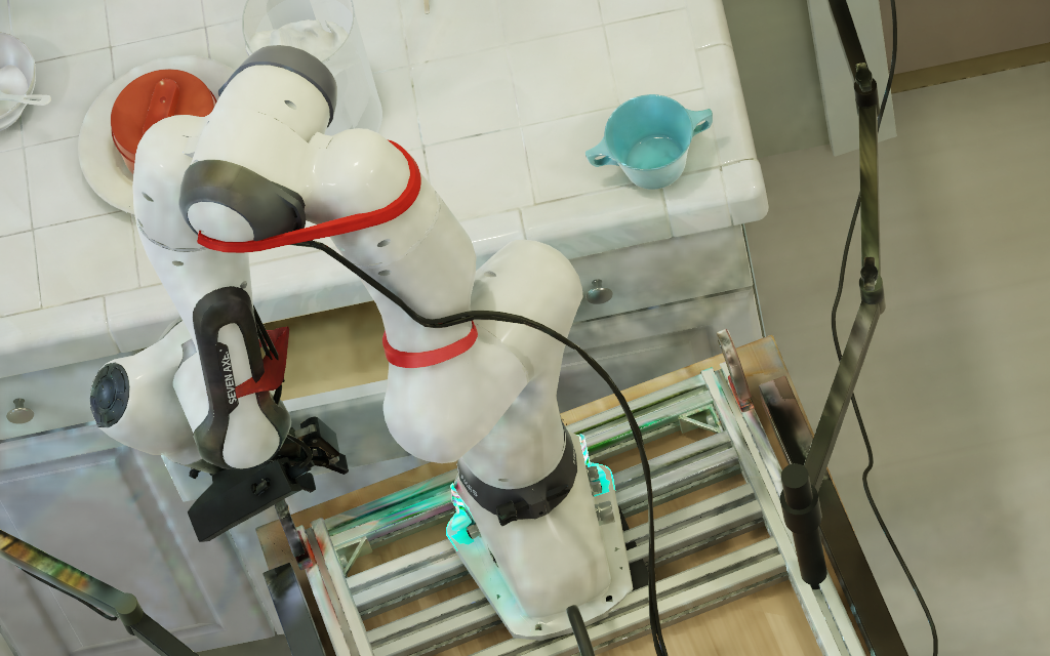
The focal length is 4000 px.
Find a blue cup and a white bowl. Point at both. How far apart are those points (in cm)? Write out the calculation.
Blue cup: at (642, 133), depth ≈ 439.3 cm
White bowl: at (24, 57), depth ≈ 453.0 cm
Offset in the image plane ≈ 70.2 cm
Depth offset = 453.0 - 439.3 = 13.7 cm
Straight-line distance = sqrt(offset in the image plane^2 + depth offset^2) = sqrt(70.2^2 + 13.7^2) = 71.5 cm
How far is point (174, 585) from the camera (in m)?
4.936
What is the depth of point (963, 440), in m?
5.209
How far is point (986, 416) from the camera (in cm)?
522.1
